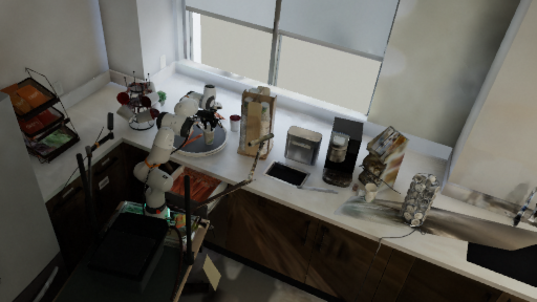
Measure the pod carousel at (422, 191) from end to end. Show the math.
Real size ≈ 33.8 cm
Opposite edges: (409, 222), (430, 174)
Size in pixels = √((430 - 409)² + (222 - 174)²) = 52 px
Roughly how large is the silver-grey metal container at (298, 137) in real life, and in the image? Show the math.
Real size ≈ 23.9 cm
Opposite edges: (286, 141), (319, 150)
Size in pixels = √((319 - 286)² + (150 - 141)²) = 34 px
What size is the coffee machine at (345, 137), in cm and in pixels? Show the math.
Real size ≈ 36.0 cm
Opposite edges: (338, 170), (350, 119)
Size in pixels = √((350 - 338)² + (170 - 119)²) = 52 px
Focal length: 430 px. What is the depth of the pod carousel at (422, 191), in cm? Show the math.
Depth = focal length · real size / size in pixels = 430 · 33.8 / 52 = 279.5 cm
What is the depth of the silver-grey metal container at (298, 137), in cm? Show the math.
Depth = focal length · real size / size in pixels = 430 · 23.9 / 34 = 302.3 cm
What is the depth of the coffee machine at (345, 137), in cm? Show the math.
Depth = focal length · real size / size in pixels = 430 · 36.0 / 52 = 297.7 cm
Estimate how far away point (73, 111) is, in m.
3.335
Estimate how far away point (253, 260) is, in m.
3.291
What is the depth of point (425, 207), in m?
2.565
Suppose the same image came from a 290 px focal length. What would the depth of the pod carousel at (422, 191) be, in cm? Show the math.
Depth = focal length · real size / size in pixels = 290 · 33.8 / 52 = 188.5 cm
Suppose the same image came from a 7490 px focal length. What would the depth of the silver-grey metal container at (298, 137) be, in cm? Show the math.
Depth = focal length · real size / size in pixels = 7490 · 23.9 / 34 = 5265.0 cm
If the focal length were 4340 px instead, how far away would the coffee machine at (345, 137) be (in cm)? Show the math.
Depth = focal length · real size / size in pixels = 4340 · 36.0 / 52 = 3004.6 cm
